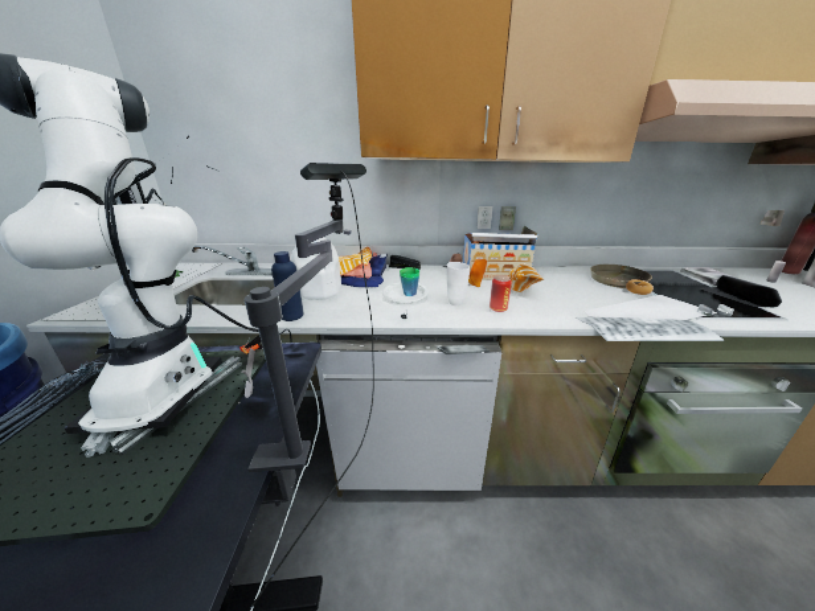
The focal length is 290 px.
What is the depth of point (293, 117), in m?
1.256
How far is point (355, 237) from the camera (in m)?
1.457
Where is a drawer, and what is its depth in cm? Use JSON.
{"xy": [544, 353], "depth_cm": 98.8}
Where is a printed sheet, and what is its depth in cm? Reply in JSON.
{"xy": [654, 327], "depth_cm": 94.2}
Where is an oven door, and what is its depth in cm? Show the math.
Position in the image: (637, 439)
Opposite edges: (624, 431), (793, 434)
Size in the image = sqrt((793 - 624)^2 + (434 - 431)^2) = 169 px
Physical size: about 64.9 cm
Depth = focal length * physical size / size in the image = 290 * 64.9 / 169 = 111.4 cm
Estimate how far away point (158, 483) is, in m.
0.492
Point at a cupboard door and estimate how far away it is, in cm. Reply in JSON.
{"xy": [535, 427], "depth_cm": 111.7}
